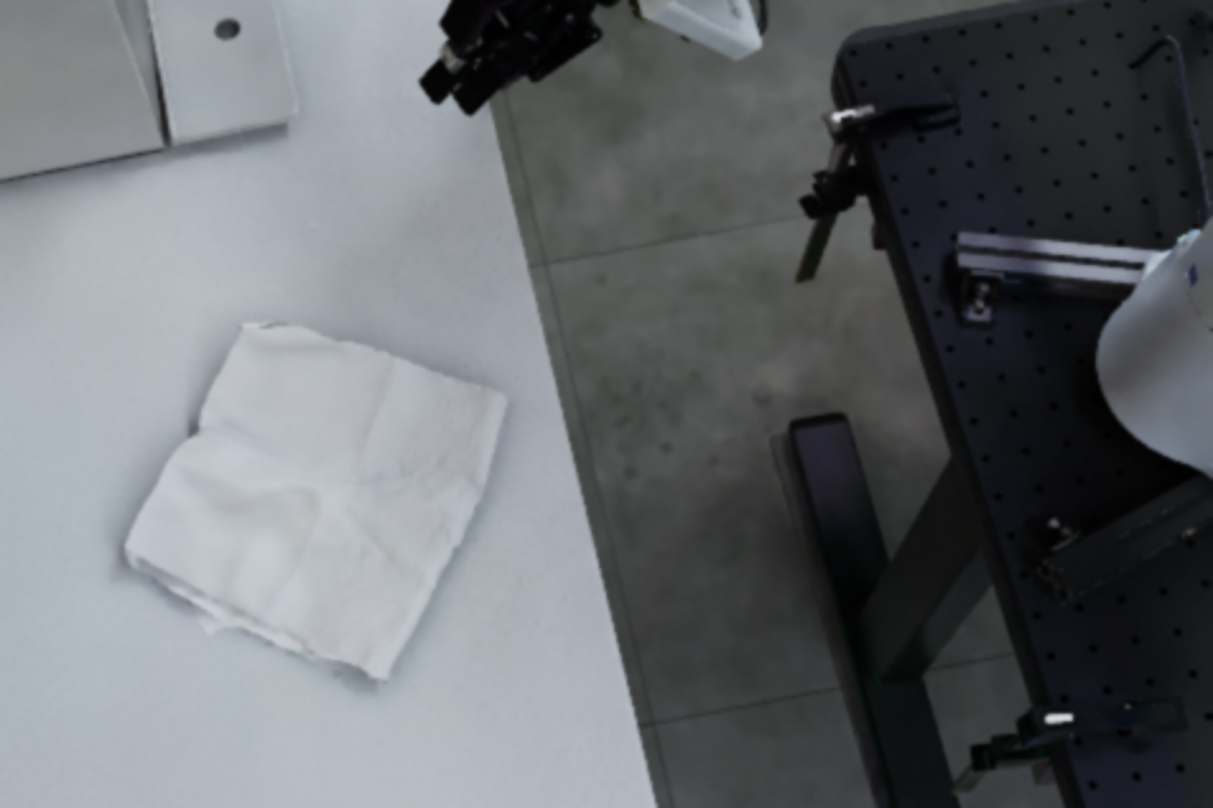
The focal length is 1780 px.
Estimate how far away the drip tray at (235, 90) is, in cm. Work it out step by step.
Physical span ≈ 9.8 cm
Opposite edges: (153, 47), (280, 20)
Apparent span = √((280 − 153)² + (47 − 20)²) = 130 px
Distance from the camera = focal length × physical span / apparent span = 1780 × 9.8 / 130 = 134.2 cm
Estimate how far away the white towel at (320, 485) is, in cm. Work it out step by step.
Physical span ≈ 20.8 cm
Opposite edges: (249, 629), (387, 353)
Apparent span = √((387 − 249)² + (629 − 353)²) = 309 px
Distance from the camera = focal length × physical span / apparent span = 1780 × 20.8 / 309 = 119.8 cm
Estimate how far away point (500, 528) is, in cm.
120.3
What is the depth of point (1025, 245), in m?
1.322
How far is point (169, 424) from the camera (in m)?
1.251
